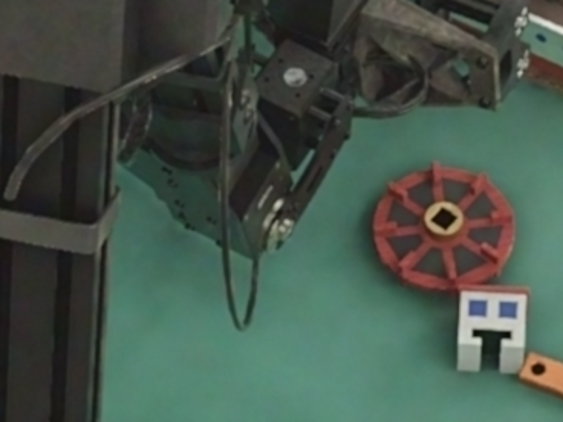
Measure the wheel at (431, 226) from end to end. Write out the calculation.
Real span ≈ 6.8 cm
Endpoints: (375, 214), (512, 245)
Apparent span = √((512 − 375)² + (245 − 214)²) = 140 px
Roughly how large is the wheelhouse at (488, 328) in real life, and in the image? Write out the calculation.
Real span ≈ 3.0 cm
Endpoints: (459, 327), (524, 330)
Apparent span = √((524 − 459)² + (330 − 327)²) = 65 px
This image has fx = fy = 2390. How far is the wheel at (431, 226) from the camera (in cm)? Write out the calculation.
Distance = focal length × real span ÷ apparent span = 2390 × 6.8 ÷ 140 = 116.1 cm
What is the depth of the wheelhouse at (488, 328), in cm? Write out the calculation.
Distance = focal length × real span ÷ apparent span = 2390 × 3.0 ÷ 65 = 110.3 cm
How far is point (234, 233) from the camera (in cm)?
101.9
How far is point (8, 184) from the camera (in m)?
0.762
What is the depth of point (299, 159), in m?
1.080
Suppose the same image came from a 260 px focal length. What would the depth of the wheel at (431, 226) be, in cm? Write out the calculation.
Distance = focal length × real span ÷ apparent span = 260 × 6.8 ÷ 140 = 12.6 cm
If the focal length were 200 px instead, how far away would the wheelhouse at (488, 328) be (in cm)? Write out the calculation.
Distance = focal length × real span ÷ apparent span = 200 × 3.0 ÷ 65 = 9.2 cm
